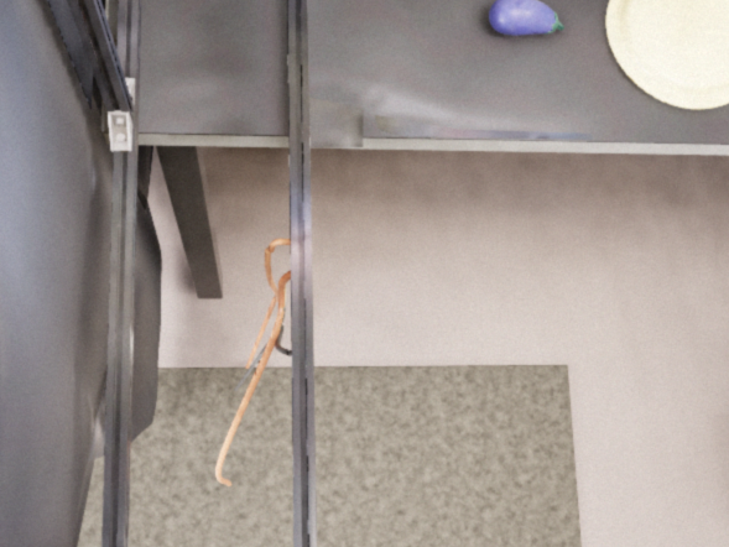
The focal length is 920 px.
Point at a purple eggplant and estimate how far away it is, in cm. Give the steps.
Position in the image: (521, 8)
Edge pixels: (488, 15), (556, 15)
Size in pixels = 556 - 488 = 68 px
Real size ≈ 7.1 cm
Depth = focal length × real size / size in pixels = 920 × 7.1 / 68 = 96.1 cm
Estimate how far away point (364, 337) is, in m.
1.635
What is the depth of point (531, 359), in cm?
165.8
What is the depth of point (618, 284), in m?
1.707
